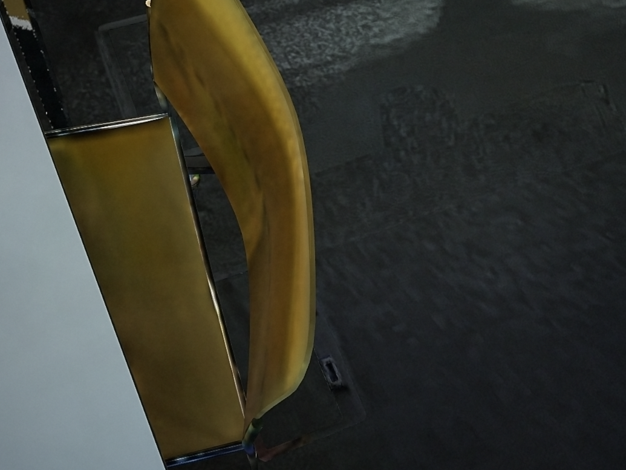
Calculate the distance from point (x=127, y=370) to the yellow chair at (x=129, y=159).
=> 48.1 cm.
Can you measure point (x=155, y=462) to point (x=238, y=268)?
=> 84.7 cm.
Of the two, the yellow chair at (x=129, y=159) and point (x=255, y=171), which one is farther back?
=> The yellow chair at (x=129, y=159).
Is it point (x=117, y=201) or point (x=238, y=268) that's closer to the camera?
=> Point (x=117, y=201).
